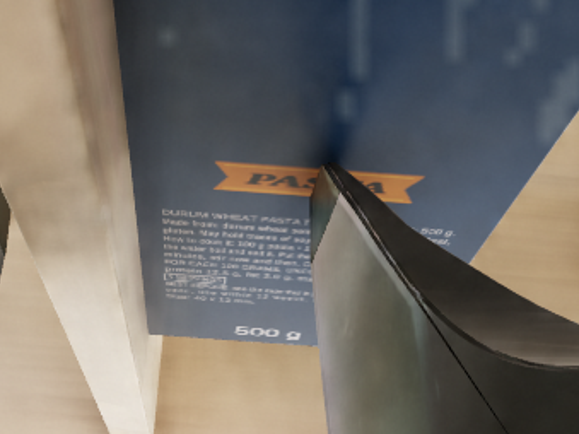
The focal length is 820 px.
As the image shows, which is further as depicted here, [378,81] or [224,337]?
[224,337]

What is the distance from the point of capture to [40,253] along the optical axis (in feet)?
0.432

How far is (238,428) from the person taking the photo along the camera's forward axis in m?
0.295

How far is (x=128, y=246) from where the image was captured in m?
0.157

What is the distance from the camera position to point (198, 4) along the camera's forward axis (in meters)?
0.113

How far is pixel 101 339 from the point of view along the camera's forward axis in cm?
17.3

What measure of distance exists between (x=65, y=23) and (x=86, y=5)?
0.039 ft

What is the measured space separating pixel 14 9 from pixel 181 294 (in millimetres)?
129

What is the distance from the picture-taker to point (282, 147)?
0.143m

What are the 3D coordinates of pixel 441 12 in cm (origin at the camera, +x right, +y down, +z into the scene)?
(2.0, -2.8, 11.4)

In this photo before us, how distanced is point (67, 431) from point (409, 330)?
0.736 ft

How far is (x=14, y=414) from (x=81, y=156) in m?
0.213

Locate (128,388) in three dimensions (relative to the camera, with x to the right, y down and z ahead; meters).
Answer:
(-0.042, 0.045, 0.212)

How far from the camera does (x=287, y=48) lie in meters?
0.121

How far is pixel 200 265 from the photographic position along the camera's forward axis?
0.609ft

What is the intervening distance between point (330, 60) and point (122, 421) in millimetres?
164

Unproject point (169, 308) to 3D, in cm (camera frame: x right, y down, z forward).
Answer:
(-3.1, 2.3, 20.9)

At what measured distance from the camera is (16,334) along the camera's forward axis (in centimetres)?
29.9

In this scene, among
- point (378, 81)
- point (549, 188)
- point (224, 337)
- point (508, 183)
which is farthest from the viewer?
point (549, 188)

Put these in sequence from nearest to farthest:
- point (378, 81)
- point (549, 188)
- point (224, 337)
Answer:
point (378, 81) → point (224, 337) → point (549, 188)

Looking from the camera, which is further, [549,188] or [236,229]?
[549,188]

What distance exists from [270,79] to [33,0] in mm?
55

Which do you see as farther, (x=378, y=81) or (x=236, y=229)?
(x=236, y=229)
